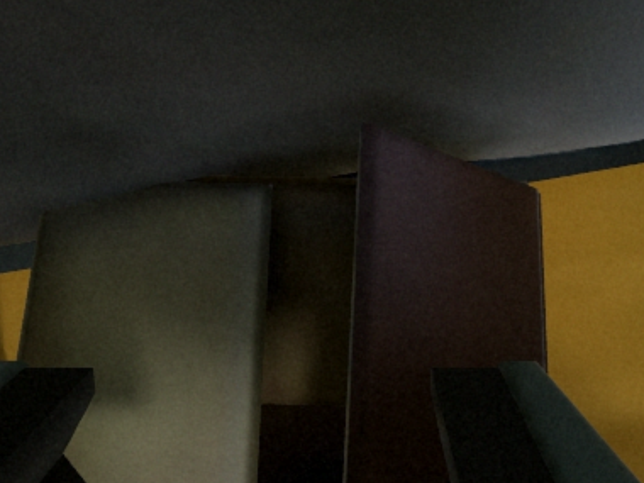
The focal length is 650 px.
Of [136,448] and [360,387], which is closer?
[360,387]

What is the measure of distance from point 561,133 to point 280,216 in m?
0.06

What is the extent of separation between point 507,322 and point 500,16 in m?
0.04

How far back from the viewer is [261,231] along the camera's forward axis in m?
0.11

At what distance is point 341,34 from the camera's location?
7.4cm

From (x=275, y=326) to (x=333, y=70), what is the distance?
0.164 feet

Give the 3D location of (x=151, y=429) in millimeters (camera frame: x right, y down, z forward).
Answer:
(-26, 29, 101)

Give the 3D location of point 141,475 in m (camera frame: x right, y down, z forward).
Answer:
(-0.027, 0.035, 0.100)

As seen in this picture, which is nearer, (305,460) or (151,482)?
(151,482)

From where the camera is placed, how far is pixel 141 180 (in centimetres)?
10.8

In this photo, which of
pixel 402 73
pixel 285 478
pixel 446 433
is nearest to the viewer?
pixel 446 433

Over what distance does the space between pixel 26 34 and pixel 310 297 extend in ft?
0.21

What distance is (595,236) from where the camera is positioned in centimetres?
19.8

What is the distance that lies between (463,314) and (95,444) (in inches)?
2.34

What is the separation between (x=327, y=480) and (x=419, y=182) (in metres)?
0.11

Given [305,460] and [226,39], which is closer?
[226,39]

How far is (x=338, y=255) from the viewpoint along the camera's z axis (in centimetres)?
11.3

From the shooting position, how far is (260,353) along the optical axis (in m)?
0.10

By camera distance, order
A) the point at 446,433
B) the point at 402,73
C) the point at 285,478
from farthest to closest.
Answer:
1. the point at 285,478
2. the point at 402,73
3. the point at 446,433

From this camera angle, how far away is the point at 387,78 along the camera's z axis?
8.7cm

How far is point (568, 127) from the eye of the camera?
0.12 m

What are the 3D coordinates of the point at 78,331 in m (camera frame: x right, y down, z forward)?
(-0.039, 0.014, 0.108)

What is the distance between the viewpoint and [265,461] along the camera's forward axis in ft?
0.61
